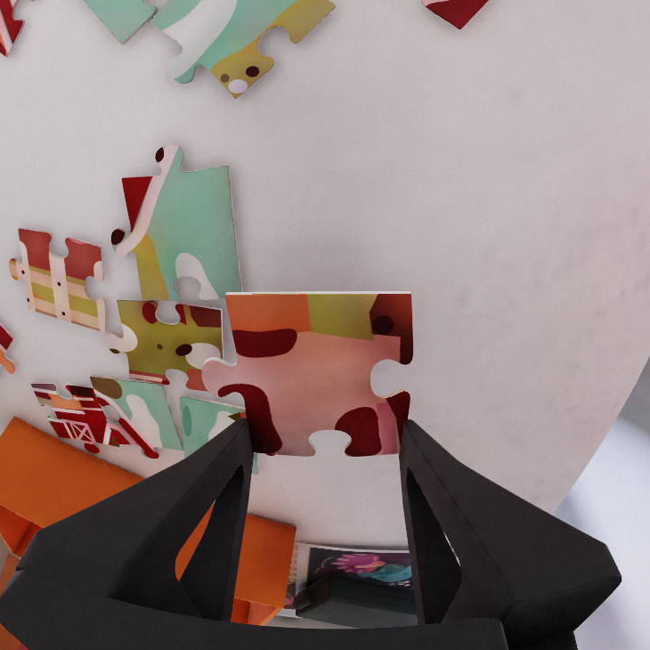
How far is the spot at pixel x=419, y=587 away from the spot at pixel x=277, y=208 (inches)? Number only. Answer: 5.3
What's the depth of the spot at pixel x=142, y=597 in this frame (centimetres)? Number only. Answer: 4.9
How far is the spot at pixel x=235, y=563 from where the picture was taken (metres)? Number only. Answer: 0.097
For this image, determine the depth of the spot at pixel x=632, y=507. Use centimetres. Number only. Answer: 47.5
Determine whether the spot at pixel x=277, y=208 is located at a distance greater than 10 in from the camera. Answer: no
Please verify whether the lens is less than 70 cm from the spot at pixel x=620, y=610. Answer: yes
